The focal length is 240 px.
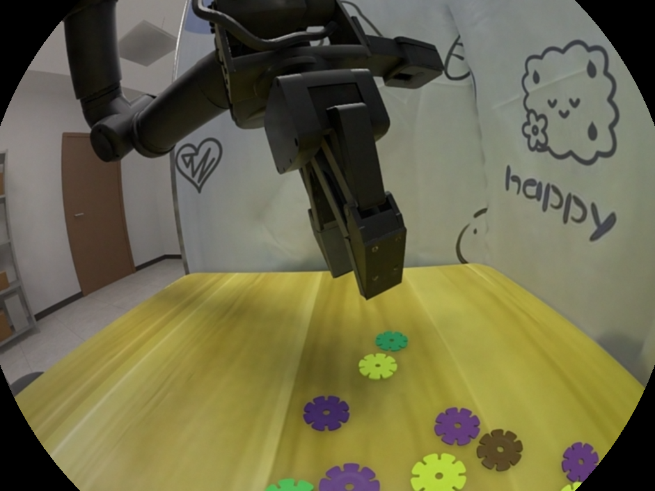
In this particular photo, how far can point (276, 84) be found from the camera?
10.2 cm

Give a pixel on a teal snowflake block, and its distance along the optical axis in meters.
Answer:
[398,342], 0.210 meters

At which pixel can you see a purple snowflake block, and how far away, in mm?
[318, 406], 143 mm

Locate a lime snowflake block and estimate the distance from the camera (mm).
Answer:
(382, 371), 175 mm

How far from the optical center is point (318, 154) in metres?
0.130

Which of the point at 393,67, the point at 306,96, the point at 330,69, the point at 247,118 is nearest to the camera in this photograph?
the point at 306,96

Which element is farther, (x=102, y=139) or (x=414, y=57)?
(x=102, y=139)

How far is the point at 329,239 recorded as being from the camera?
177 millimetres

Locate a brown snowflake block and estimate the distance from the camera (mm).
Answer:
(489, 444), 86 mm

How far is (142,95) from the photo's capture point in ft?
0.860

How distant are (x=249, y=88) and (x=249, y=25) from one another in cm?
5.5

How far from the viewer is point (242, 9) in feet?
0.310

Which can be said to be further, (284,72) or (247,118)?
(247,118)

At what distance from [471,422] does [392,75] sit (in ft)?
0.868

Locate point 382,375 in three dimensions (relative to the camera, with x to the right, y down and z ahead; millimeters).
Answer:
(44, 105, 171)

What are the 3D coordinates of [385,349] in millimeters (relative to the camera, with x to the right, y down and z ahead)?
(53, 96, 203)

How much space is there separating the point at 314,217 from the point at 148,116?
265 mm

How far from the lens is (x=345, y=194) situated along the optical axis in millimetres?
121

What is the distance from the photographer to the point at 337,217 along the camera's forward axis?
0.428 feet

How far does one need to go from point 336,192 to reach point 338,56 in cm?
9.2

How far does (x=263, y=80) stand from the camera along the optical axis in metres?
0.116
